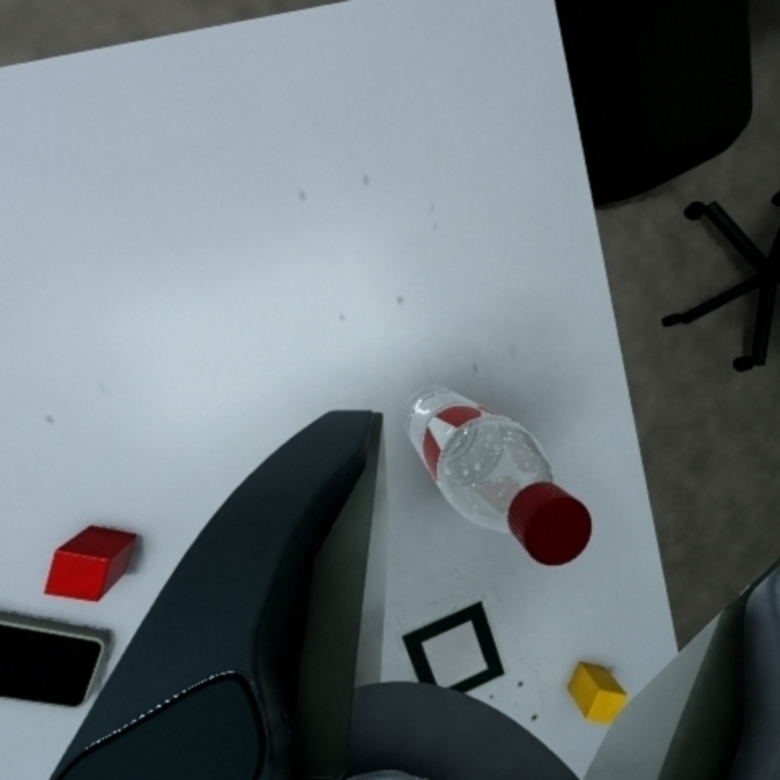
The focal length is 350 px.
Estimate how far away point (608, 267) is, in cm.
118.1
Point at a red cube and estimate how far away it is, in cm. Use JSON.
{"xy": [103, 563], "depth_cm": 28.7}
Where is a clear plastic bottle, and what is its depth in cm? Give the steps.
Position in the image: (457, 431)
Endpoints: (442, 491), (508, 417)
Apparent size = √((508 - 442)² + (491 - 417)²) = 99 px
Actual size ≈ 5.8 cm
Distance from the camera = focal length · actual size / apparent size = 350 · 5.8 / 99 = 20.5 cm
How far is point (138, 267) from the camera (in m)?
0.297
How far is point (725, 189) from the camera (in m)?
1.217
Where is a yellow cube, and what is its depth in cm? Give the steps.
Position in the image: (597, 684)
Endpoints: (577, 706), (613, 677)
Apparent size = √((613 - 577)² + (706 - 677)²) = 46 px
Actual size ≈ 5.6 cm
Distance from the camera = focal length · actual size / apparent size = 350 · 5.6 / 46 = 42.6 cm
